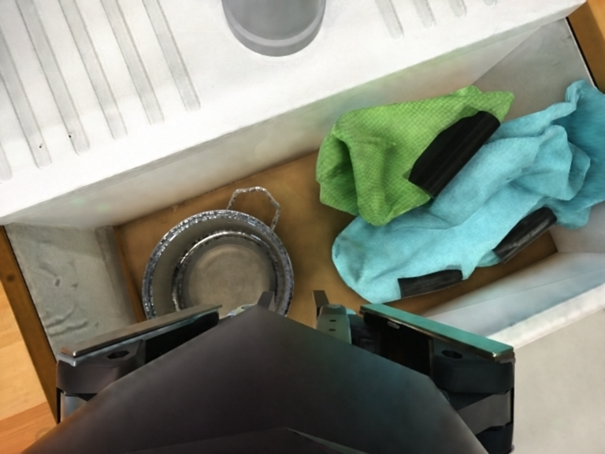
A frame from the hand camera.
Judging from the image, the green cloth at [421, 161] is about 9 centimeters long.
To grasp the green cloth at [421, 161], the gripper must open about 6 centimeters.
